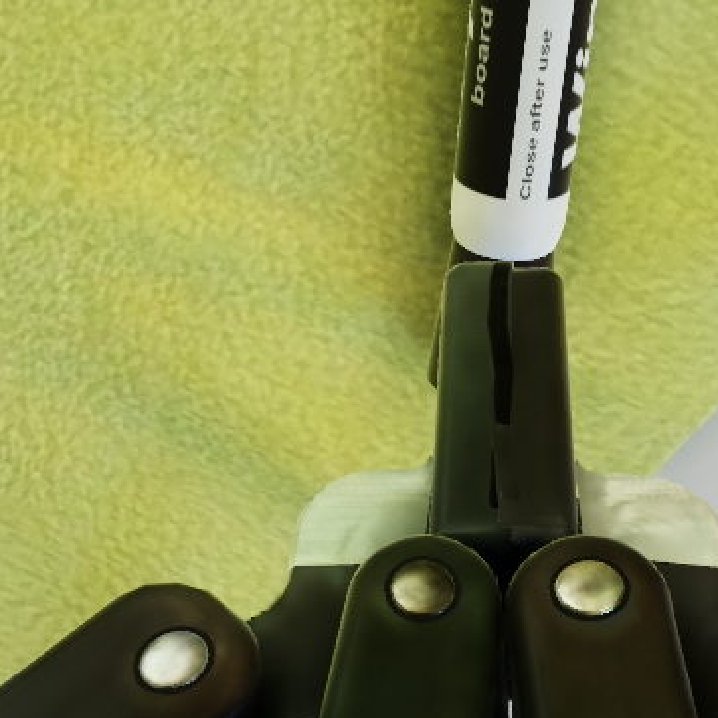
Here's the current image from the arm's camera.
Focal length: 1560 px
Where along the depth axis is point (596,133), counting from the camera?
(A) 5 centimeters (B) 23 centimeters (C) 9 centimeters (D) 14 centimeters
(B) 23 centimeters
How far away from the viewer does point (252,14) sit?
(A) 11 centimeters (B) 5 centimeters (C) 47 centimeters (D) 22 centimeters
(D) 22 centimeters
distance camera point (145,210)
(A) 13 centimeters (B) 24 centimeters (C) 44 centimeters
(B) 24 centimeters
the camera and point (283,179) more than 17 centimeters apart?
(A) No (B) Yes
(B) Yes
